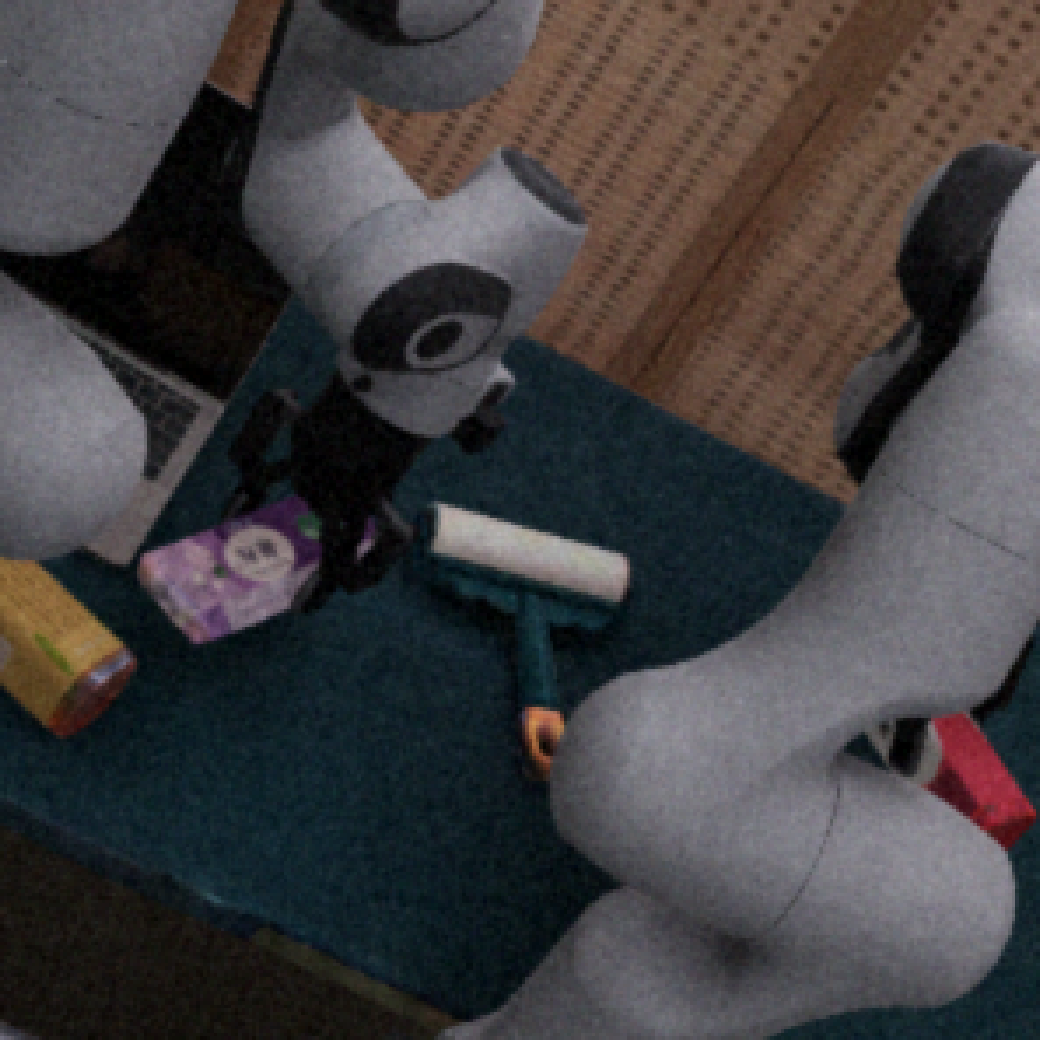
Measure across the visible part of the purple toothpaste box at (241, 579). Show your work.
Actual span ≈ 7.1 cm
Edges: (220, 525), (258, 622)
Apparent span = √((258 − 220)² + (622 − 525)²) = 104 px
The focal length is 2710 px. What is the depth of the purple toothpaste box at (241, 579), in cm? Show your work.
Depth = focal length × actual span / apparent span = 2710 × 7.1 / 104 = 185.0 cm
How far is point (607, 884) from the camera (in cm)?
183.6
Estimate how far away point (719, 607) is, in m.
2.11
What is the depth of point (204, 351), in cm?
196.7
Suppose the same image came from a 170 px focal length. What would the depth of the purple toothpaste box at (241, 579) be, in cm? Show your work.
Depth = focal length × actual span / apparent span = 170 × 7.1 / 104 = 11.6 cm
